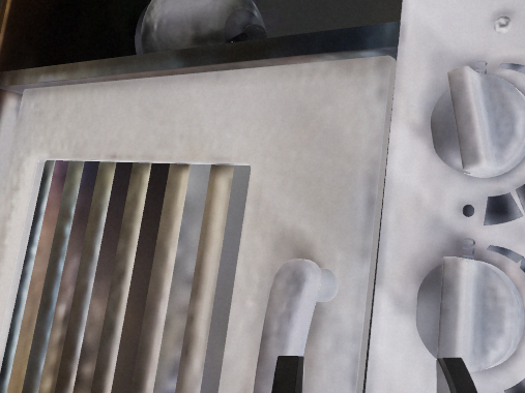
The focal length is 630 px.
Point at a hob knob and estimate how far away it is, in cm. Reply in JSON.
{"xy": [464, 117], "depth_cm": 22.5}
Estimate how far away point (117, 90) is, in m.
0.396
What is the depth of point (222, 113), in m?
0.337
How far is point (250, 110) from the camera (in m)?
0.326
